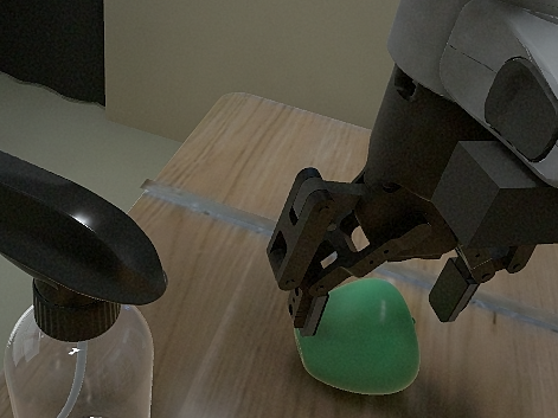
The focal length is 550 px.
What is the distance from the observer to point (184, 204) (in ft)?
1.54

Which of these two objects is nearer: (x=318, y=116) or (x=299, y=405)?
(x=299, y=405)

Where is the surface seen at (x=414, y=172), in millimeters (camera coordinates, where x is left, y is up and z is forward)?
(-56, 15, 234)

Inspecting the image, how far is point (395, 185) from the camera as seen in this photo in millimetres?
251

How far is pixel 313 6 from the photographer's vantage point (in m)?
1.69

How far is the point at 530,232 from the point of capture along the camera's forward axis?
0.18 m

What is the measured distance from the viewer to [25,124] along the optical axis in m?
2.00

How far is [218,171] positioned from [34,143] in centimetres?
163.3

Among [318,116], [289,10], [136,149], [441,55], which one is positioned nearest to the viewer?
[441,55]

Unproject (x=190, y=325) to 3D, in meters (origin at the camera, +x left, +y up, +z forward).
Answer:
(0.060, -0.079, 0.372)

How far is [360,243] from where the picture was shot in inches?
18.61

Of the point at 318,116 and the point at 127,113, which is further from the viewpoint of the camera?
the point at 127,113

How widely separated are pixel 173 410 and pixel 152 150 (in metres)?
1.78

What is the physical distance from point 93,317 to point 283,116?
1.462 feet

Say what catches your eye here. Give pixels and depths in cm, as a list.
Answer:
- black sprayer [27, 200]: 17.7 cm

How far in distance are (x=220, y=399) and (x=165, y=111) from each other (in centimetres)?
180.6

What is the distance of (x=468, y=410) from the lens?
0.36 m

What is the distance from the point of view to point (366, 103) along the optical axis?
182.6 centimetres
